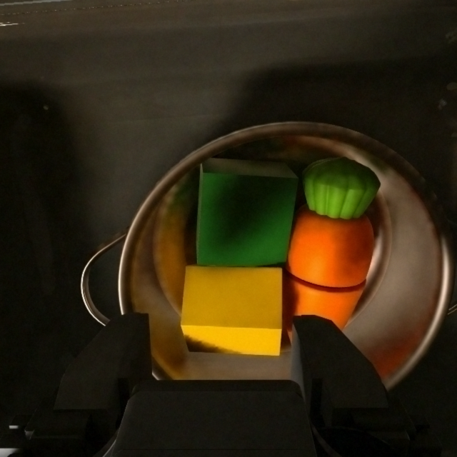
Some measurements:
the green block at pixel (233,193) breadth:
3.7 cm
